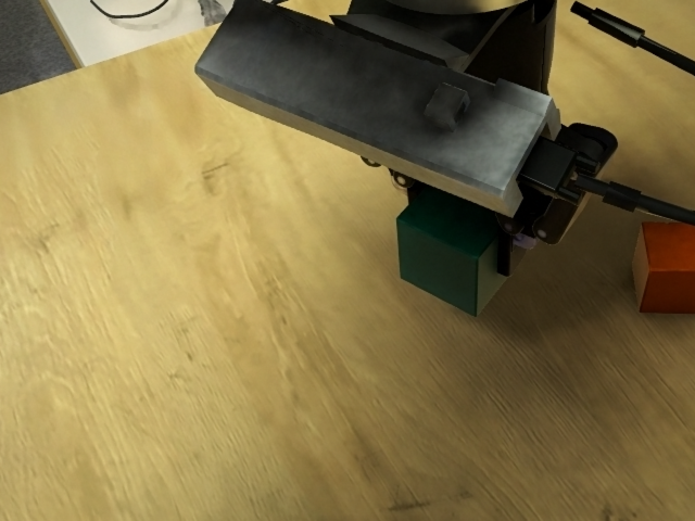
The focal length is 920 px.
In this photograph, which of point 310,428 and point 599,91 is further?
point 599,91

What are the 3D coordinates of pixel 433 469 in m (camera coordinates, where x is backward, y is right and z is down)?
(-0.493, 0.046, 0.112)

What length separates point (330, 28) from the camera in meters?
0.332

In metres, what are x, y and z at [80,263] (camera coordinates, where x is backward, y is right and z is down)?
(-0.613, -0.179, 0.002)

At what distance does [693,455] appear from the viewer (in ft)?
1.599

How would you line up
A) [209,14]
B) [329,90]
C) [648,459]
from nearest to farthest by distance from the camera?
[329,90]
[648,459]
[209,14]

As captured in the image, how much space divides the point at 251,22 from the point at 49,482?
294 mm

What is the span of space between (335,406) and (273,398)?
0.120 ft

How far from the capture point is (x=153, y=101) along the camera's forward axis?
72.4cm

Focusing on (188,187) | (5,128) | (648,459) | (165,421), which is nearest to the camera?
(648,459)

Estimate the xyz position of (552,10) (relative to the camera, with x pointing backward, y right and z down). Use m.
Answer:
(-0.365, 0.081, -0.099)

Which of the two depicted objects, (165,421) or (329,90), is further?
(165,421)

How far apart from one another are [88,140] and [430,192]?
32.8cm

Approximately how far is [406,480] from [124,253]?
253 mm

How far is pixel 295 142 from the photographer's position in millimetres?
679

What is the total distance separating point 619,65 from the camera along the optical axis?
28.00 inches

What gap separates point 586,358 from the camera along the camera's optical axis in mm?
533

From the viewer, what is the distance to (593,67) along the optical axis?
0.712m

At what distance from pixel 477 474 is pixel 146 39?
0.774m

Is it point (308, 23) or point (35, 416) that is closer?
point (308, 23)

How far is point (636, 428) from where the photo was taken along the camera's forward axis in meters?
0.501

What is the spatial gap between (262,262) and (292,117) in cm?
27.7

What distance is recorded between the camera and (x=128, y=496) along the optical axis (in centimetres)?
49.5
